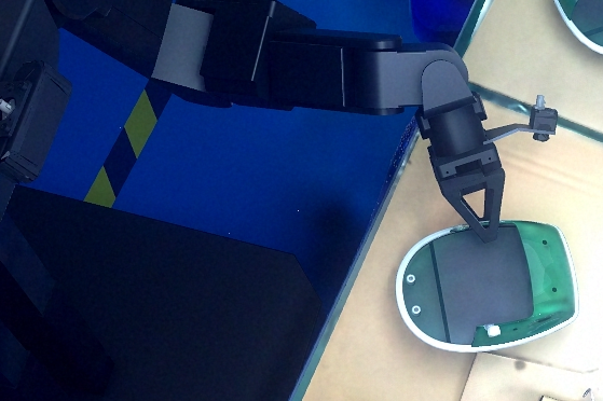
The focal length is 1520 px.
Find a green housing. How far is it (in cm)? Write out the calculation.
Position in the image: (458, 304)
Edge pixels: (396, 298), (576, 273)
Size in the image = √((576 - 396)² + (298 - 273)²) = 182 px
Physical size ≈ 19.0 cm
Depth = focal length · physical size / size in the image = 1520 · 19.0 / 182 = 158.7 cm
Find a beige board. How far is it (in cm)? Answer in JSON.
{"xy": [497, 388], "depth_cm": 165.4}
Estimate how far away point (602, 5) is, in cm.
178.9
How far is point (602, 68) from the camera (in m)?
1.795
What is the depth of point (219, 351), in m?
2.199
